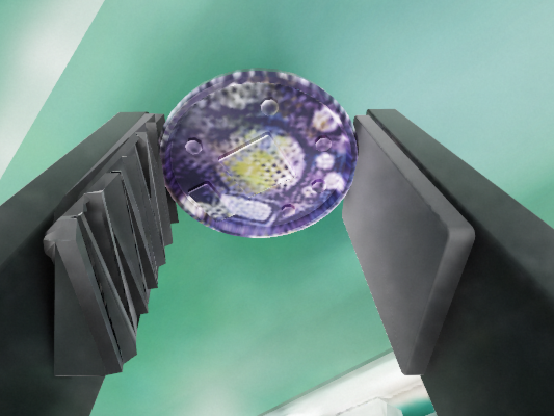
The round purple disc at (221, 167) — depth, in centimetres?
Close to 7.8 cm.

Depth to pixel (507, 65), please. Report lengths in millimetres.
Depth: 139 mm.

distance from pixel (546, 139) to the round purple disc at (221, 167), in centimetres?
Straight line: 15.7 cm.

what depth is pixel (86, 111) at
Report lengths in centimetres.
Close to 14.1 cm.

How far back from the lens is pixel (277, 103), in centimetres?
Close to 6.7 cm.

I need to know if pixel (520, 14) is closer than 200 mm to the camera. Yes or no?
yes

